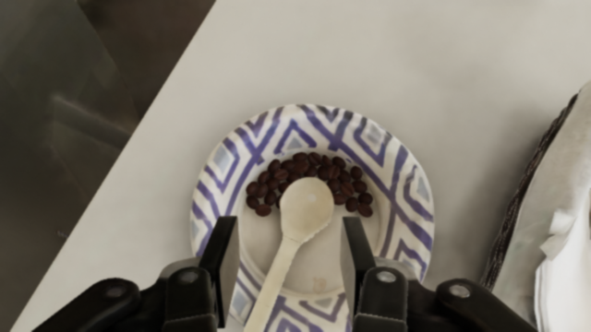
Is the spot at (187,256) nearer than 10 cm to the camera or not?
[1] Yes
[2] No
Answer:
2
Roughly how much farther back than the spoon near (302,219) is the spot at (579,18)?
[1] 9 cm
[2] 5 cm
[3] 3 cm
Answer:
2
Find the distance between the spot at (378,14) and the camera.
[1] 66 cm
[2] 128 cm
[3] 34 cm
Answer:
3
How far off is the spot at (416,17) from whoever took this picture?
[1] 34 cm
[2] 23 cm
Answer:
1
